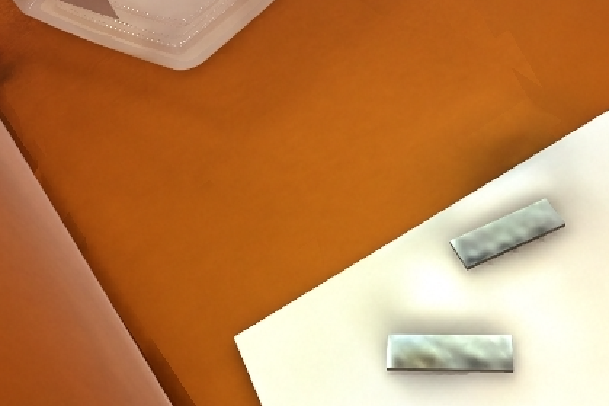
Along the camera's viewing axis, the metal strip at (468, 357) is 0.39 metres out.
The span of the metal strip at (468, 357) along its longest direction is 0.06 metres.
